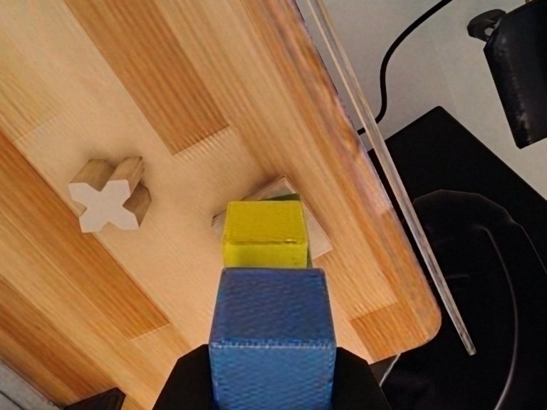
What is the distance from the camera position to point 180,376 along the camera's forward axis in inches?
4.63

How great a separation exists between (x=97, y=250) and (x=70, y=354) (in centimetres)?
8.2

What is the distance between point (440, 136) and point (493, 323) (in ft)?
1.244

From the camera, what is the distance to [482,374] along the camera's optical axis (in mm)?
337

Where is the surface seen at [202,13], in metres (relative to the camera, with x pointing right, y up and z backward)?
(-0.028, 0.075, -0.175)

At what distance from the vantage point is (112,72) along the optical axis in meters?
0.185

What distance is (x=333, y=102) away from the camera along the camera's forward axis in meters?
0.193

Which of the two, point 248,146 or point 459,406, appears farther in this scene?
point 459,406

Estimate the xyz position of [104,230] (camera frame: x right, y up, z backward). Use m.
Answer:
(-0.085, -0.013, -0.224)

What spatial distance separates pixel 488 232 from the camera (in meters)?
0.426

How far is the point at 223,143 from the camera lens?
20.2 centimetres

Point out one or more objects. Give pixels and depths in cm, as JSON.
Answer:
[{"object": "blue arch block", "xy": [288, 329], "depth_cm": 10.5}]

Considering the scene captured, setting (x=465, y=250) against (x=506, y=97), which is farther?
(x=465, y=250)

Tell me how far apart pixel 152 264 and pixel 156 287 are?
0.051 feet

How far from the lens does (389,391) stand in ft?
1.236

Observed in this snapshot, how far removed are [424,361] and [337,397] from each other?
298mm

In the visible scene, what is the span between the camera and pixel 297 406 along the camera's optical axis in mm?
112

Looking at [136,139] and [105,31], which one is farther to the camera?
[136,139]
